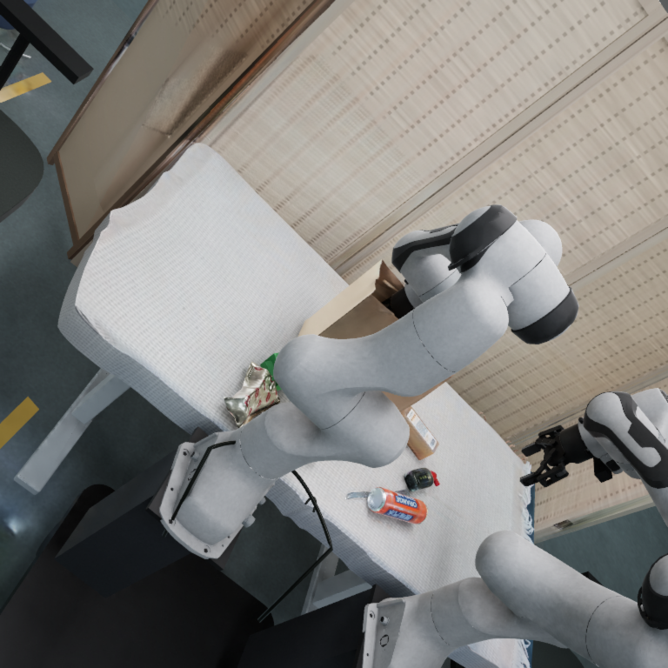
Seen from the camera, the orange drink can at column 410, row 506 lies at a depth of 1.57 m.
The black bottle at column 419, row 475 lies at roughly 1.69 m from the camera.
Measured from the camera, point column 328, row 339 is 1.06 m away.
